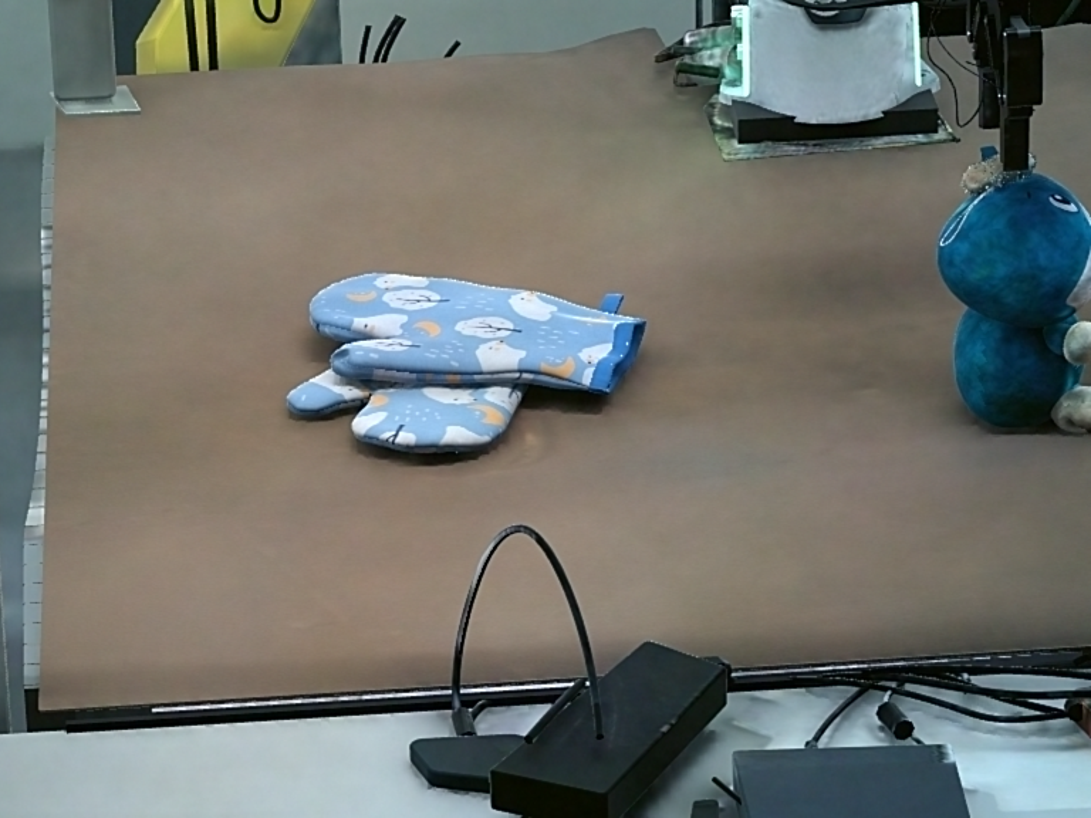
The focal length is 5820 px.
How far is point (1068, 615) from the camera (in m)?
4.10
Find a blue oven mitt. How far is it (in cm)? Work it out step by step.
Location: (415, 335)
Edges: (311, 321), (639, 348)
Span in the image = √((639 - 311)² + (348 - 321)²) = 329 px
Actual span ≈ 25.6 cm
Depth = focal length · actual span / span in the image = 5820 · 25.6 / 329 = 452.9 cm
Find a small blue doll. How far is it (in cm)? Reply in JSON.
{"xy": [1036, 243], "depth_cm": 431.1}
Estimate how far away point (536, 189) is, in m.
4.84
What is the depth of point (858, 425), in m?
4.40
